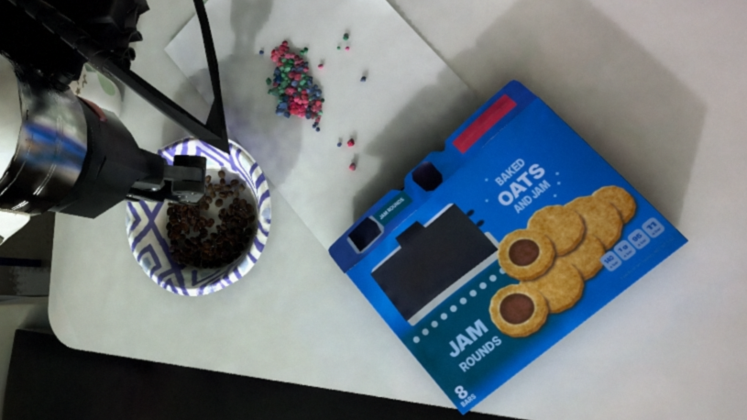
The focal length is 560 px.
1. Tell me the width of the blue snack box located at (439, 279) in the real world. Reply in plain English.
To fit around the blue snack box located at (439, 279), the fingers should spread 19.7 cm.
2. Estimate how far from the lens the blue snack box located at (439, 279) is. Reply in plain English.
From the viewpoint of this photo, the blue snack box located at (439, 279) is 43.1 cm away.
